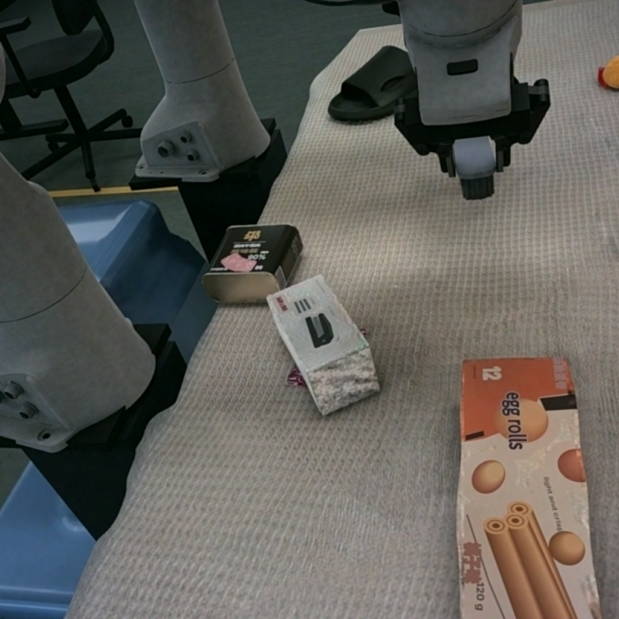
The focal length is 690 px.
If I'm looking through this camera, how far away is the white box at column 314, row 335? 642 millimeters
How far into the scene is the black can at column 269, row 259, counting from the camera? 776 millimeters
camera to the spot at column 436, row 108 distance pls 489 millimeters
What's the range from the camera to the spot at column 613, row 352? 621 millimeters
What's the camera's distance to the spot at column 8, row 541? 1181 millimeters
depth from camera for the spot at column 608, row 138 887 millimeters
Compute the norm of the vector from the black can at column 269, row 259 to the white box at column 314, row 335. 164 millimeters
